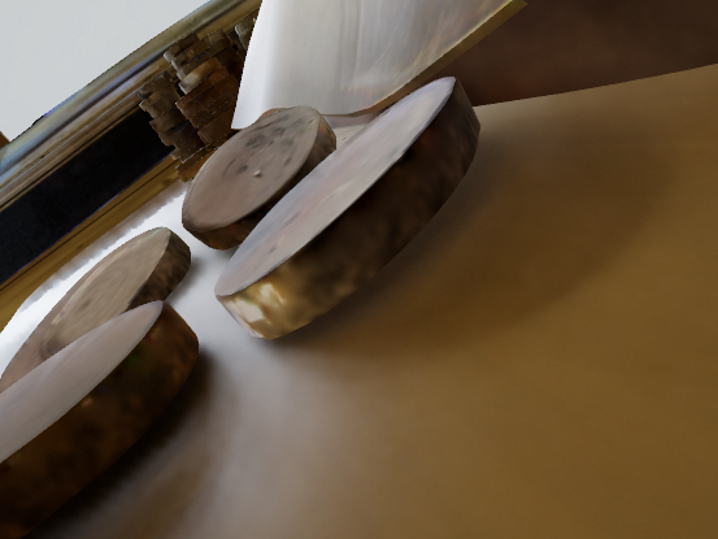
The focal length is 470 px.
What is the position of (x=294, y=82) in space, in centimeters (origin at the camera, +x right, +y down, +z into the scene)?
(-3.4, -9.5, 24.1)

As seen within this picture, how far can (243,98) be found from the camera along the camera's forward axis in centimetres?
37.7

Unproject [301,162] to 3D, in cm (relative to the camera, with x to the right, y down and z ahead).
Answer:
(-1.9, -3.4, 14.9)

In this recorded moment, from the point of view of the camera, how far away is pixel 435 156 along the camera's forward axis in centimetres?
7.6

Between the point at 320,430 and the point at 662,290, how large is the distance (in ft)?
0.134

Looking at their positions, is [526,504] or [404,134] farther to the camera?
[404,134]

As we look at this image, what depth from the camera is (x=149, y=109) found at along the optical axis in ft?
1.748

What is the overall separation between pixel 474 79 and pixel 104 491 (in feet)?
0.720

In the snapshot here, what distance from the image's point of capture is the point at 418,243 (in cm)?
8.4

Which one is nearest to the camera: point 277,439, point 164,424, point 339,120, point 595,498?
point 595,498

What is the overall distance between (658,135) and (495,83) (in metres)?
0.162

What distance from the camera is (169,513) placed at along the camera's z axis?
61 millimetres

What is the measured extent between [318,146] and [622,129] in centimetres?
9.6

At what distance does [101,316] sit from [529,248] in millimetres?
137

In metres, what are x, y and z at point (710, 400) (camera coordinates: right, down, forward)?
(0.027, 0.010, 0.037)

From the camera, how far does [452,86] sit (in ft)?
0.287

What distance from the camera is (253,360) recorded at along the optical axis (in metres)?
0.083

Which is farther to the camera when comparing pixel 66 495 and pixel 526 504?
pixel 66 495

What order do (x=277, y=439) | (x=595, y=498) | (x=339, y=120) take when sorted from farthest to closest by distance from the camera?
(x=339, y=120) → (x=277, y=439) → (x=595, y=498)

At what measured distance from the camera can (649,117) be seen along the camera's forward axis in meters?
0.075

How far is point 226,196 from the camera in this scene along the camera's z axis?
16.1 cm

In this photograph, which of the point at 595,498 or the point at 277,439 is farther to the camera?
the point at 277,439

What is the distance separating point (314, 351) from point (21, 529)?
51mm
